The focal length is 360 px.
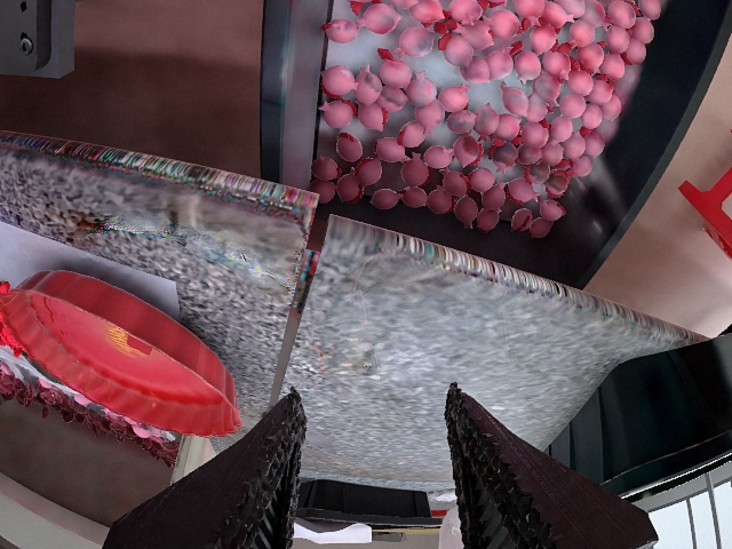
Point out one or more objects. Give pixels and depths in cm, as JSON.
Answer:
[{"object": "round pink ornament", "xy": [455, 97], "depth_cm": 32.7}, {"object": "red scalloped tray", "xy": [98, 364], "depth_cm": 31.8}]

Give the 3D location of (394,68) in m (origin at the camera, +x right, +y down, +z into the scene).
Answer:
(0.026, -0.195, 0.297)

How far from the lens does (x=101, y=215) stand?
6.99 inches

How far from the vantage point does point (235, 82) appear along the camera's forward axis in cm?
76.6

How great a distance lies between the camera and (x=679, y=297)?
1272 mm

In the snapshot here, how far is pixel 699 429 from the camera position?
19.0cm

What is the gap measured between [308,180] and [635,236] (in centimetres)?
122.6

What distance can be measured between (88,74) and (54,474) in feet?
3.405

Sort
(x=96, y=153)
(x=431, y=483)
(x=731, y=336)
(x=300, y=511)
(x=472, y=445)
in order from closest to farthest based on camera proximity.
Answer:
(x=472, y=445)
(x=96, y=153)
(x=731, y=336)
(x=300, y=511)
(x=431, y=483)

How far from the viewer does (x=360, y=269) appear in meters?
0.202

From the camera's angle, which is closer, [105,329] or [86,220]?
[86,220]

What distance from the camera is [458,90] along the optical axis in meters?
0.324

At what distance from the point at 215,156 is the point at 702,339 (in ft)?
3.709

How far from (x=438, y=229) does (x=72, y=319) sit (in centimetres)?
42.7

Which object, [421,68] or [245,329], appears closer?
[245,329]

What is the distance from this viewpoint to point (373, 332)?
24.8 centimetres

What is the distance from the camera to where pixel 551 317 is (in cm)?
22.8

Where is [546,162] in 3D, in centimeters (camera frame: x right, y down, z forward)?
(20.7, -12.8, 35.8)
